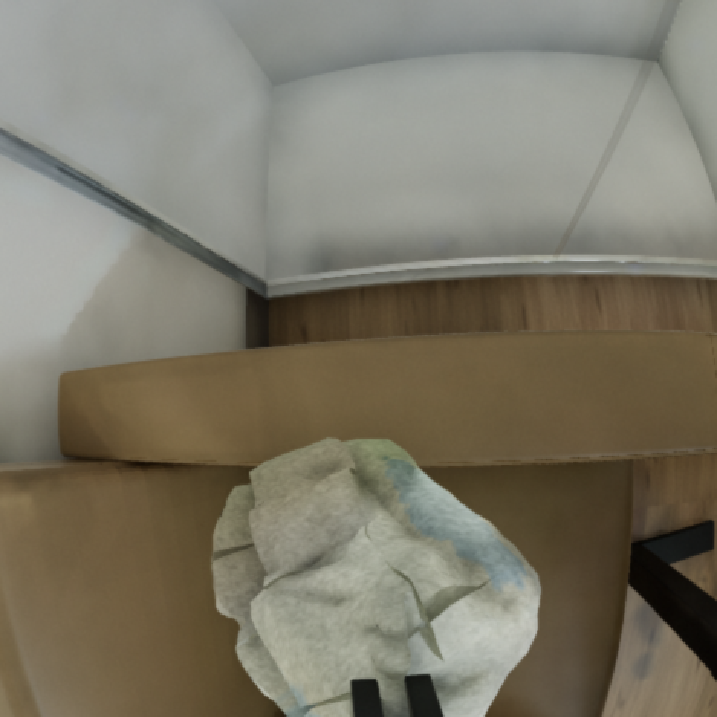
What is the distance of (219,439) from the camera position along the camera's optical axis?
0.35 m

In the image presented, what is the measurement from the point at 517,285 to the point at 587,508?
0.65 metres

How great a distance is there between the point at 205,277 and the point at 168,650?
0.71 m

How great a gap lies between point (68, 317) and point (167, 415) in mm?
280

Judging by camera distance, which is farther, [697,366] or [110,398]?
[110,398]

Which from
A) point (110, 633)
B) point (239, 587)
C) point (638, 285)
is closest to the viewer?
point (239, 587)

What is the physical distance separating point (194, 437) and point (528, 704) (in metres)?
0.59

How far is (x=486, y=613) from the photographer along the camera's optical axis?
0.11 meters

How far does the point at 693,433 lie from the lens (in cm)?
26.0

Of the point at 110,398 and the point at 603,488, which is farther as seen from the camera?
the point at 603,488

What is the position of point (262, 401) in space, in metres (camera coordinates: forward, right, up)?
(0.341, -0.079, -0.035)

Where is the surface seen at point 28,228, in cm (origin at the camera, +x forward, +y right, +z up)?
(41.8, -42.1, 18.3)

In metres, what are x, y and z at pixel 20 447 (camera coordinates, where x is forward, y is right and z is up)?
(0.392, -0.408, -0.095)

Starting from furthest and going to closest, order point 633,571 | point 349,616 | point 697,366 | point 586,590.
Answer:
point 633,571 > point 586,590 > point 697,366 > point 349,616

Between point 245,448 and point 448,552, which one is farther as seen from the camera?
point 245,448

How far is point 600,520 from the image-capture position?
0.47m

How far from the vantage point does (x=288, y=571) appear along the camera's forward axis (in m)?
0.14

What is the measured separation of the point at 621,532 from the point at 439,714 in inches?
21.13

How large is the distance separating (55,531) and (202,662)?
236 millimetres

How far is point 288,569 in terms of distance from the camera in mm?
143

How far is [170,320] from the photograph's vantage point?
0.72 meters

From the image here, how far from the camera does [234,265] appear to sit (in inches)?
37.18

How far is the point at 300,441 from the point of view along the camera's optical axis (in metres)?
0.33
